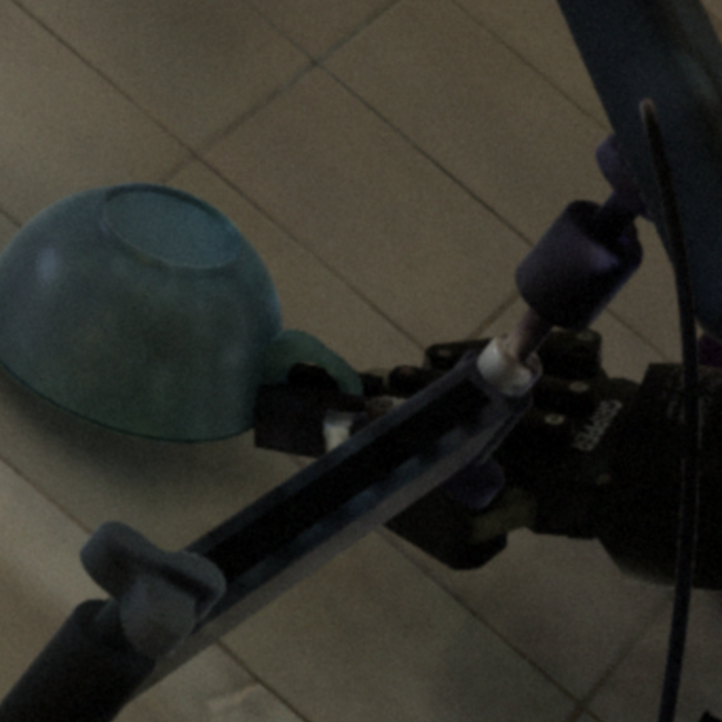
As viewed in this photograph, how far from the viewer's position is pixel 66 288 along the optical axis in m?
1.589

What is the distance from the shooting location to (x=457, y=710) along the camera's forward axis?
1622 mm

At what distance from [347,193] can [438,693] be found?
0.848 feet

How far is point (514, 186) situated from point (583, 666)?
0.267 metres

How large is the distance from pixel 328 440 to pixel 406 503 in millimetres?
192

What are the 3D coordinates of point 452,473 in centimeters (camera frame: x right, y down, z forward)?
(2.6, 3.2, 143.8)

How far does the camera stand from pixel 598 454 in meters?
1.568

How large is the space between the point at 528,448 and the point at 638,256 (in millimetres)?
167

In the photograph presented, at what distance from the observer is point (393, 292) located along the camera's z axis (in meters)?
1.786

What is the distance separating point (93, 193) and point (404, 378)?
0.117m

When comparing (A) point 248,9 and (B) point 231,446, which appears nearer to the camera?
(B) point 231,446

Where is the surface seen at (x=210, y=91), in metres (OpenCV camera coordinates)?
(-0.054, -0.097, 1.814)

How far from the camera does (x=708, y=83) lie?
1.397 m

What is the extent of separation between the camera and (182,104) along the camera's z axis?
179.7 centimetres

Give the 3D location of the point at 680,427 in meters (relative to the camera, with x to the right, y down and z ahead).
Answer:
(0.098, 0.020, 1.549)

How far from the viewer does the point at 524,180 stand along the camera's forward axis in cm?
189.9

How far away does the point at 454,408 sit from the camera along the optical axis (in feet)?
4.649

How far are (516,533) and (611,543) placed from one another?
0.519 ft

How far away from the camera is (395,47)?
1916 mm
